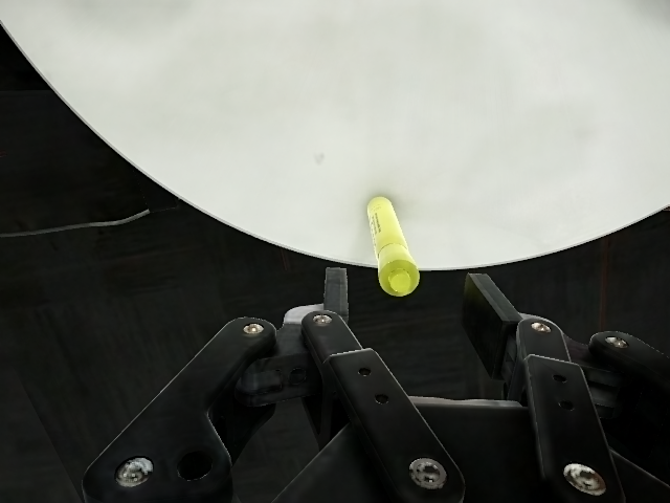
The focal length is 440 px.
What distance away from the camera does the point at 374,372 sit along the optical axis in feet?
0.31

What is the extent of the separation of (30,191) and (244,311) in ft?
1.88

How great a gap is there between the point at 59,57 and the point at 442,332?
103.5 cm

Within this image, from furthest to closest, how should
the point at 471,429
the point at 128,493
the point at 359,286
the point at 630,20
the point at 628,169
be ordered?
the point at 359,286, the point at 628,169, the point at 630,20, the point at 471,429, the point at 128,493

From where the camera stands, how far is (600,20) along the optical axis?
10.20 inches

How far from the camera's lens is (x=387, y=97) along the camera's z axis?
277 mm

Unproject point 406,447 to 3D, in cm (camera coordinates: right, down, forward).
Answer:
(1.2, 3.4, 7.5)

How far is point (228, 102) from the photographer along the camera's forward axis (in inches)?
11.00

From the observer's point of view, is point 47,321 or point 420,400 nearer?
point 420,400

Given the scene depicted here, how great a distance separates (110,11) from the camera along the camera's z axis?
0.26 m

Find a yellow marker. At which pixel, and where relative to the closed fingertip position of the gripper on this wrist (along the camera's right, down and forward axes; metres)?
[380, 225], offset (-0.001, -0.030, 0.071)

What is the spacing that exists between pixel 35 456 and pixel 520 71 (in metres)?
1.64

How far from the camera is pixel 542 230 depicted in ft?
1.00

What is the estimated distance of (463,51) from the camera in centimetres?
26.6

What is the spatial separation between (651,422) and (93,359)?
1332 millimetres

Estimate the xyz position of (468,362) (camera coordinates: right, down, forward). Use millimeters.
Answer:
(358, 296, 1173)

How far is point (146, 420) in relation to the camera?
0.08 m
